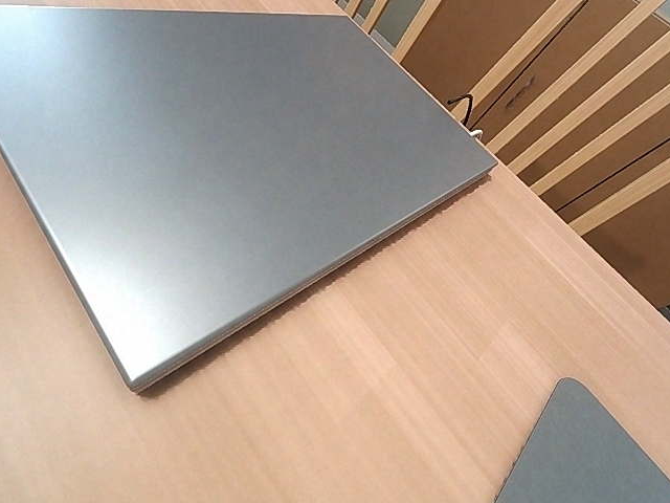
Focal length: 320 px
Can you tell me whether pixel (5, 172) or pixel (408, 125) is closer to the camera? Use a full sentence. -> Comparing pixel (5, 172) and pixel (408, 125), the smaller distance from the camera belongs to pixel (5, 172).
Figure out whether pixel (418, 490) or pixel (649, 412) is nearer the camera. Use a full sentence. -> When pixel (649, 412) and pixel (418, 490) are compared by distance to the camera, the closer is pixel (418, 490).
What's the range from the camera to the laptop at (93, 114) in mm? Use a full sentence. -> The estimated depth of the laptop at (93, 114) from the camera is 146 mm.
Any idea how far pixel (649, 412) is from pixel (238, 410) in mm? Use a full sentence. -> The direct distance between pixel (649, 412) and pixel (238, 410) works out to 262 mm.
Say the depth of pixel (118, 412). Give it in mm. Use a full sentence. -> The depth of pixel (118, 412) is 108 mm.
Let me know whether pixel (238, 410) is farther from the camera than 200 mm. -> No
